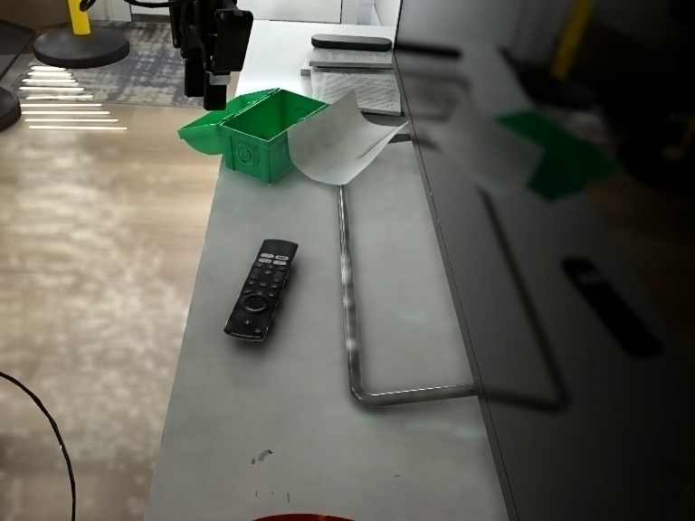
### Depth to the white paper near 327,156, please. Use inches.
35.9 in

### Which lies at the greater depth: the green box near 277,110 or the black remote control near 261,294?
the green box

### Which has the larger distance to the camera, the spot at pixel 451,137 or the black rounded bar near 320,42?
the black rounded bar near 320,42

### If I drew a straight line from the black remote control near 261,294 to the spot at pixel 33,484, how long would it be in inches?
30.8 in

